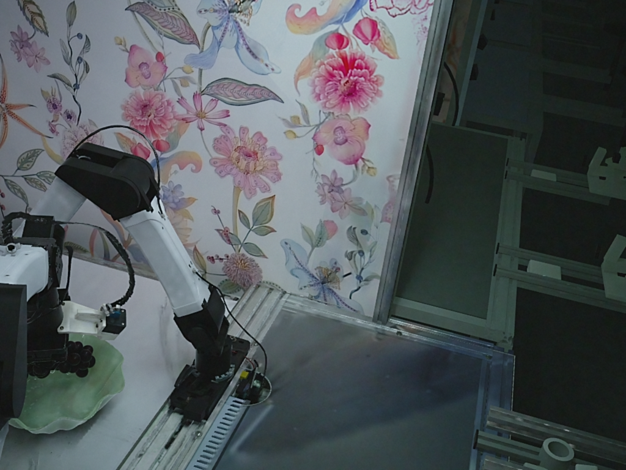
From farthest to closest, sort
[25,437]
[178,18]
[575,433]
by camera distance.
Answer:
1. [178,18]
2. [575,433]
3. [25,437]

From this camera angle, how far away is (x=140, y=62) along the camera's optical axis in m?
1.354

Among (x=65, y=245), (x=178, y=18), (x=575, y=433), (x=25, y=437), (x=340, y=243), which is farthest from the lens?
(x=65, y=245)

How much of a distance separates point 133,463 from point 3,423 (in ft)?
1.463

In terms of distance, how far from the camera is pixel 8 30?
1.408 m

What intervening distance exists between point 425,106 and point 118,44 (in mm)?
608

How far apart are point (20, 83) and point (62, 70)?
0.372 feet

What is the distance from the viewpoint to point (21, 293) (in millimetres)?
659

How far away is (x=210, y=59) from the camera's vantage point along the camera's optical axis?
4.300 ft

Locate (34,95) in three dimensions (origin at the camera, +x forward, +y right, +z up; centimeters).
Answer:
(145.9, -58.3, 29.1)

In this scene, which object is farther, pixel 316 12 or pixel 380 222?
pixel 380 222

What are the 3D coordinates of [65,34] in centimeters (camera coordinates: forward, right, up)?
(137.5, -48.8, 39.5)

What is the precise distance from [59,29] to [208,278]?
0.591 m

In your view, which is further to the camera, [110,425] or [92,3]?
[92,3]

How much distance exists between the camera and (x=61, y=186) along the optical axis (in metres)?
1.036

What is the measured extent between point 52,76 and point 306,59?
1.791 feet

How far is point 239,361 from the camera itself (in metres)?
1.254

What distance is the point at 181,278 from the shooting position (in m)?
1.107

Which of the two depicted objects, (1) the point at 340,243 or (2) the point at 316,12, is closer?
(2) the point at 316,12

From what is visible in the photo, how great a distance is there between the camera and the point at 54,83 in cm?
143.2

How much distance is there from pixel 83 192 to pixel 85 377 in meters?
0.351

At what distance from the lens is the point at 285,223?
4.664ft

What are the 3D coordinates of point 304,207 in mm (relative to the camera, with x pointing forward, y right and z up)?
(1393, -18, 56)
